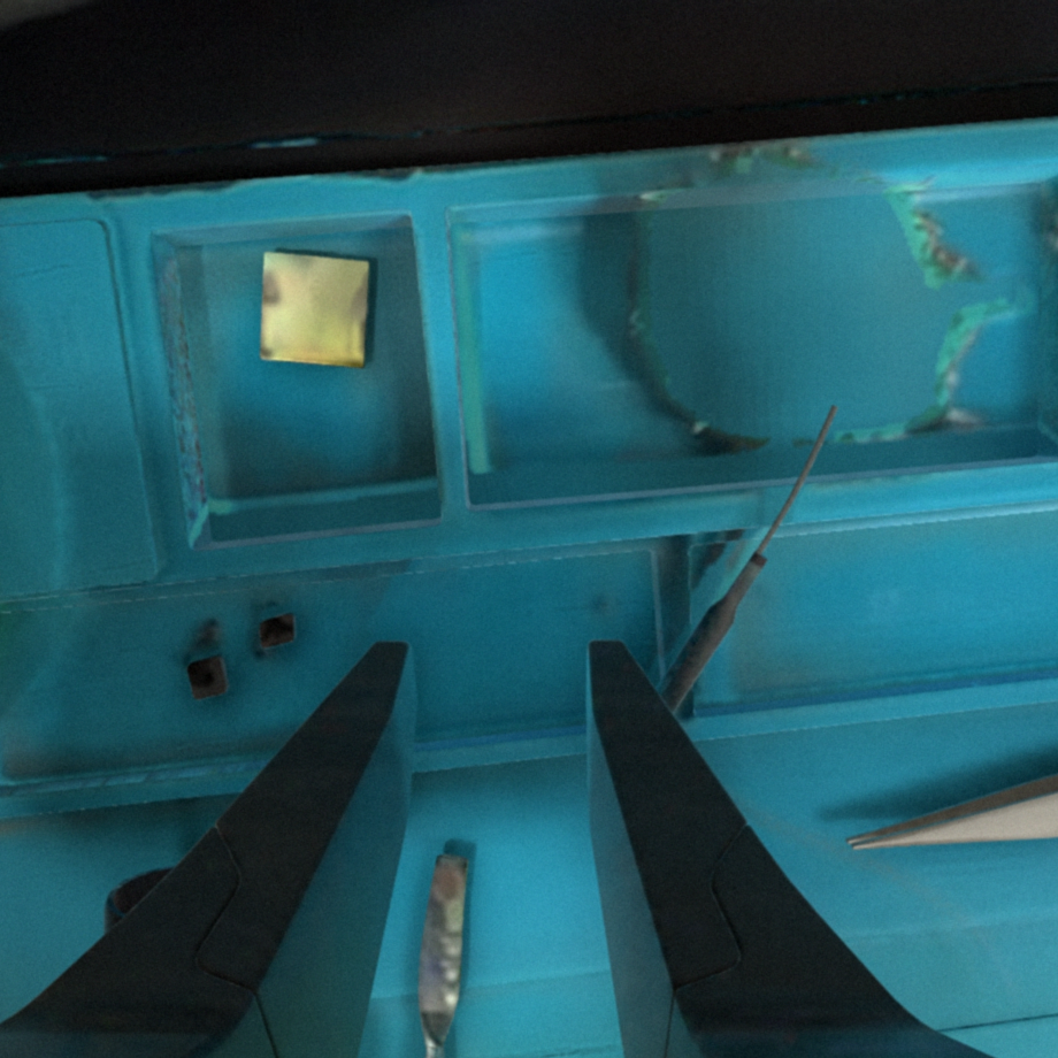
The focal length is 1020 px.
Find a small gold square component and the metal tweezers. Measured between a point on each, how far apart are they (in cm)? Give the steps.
Small gold square component: at (324, 321), depth ≈ 14.1 cm
Metal tweezers: at (1036, 812), depth ≈ 15.4 cm
Difference in the image plane ≈ 12.7 cm
Depth difference = 15.4 - 14.1 = 1.3 cm
Total distance = √(difference in the image plane² + depth difference²) = √(12.7² + 1.3²) = 12.8 cm
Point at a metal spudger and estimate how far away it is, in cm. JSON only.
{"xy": [450, 888], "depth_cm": 15.4}
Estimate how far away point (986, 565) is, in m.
0.157
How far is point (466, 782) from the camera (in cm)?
15.6
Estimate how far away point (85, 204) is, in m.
0.130
